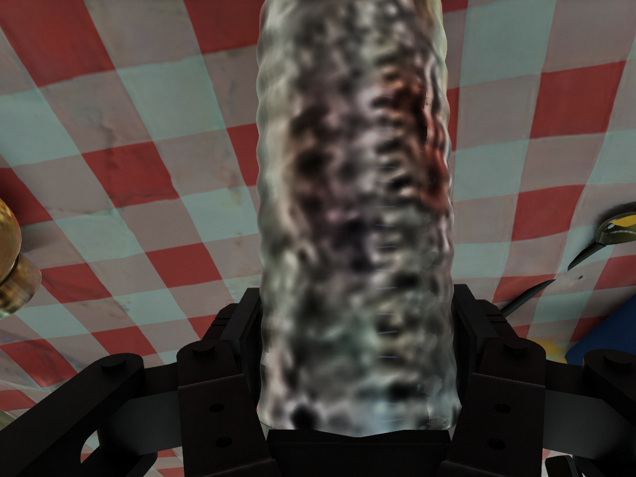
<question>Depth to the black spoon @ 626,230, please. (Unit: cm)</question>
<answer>Approx. 32.3 cm.</answer>
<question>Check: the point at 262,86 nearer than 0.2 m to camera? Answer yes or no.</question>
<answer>Yes.</answer>
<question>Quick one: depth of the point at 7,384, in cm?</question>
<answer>Approx. 42.1 cm.</answer>
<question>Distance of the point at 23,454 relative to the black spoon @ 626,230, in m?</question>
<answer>Approx. 0.352 m.</answer>
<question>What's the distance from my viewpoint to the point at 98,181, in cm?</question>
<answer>Approx. 27.2 cm.</answer>
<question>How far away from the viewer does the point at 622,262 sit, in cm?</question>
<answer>Approx. 35.4 cm.</answer>
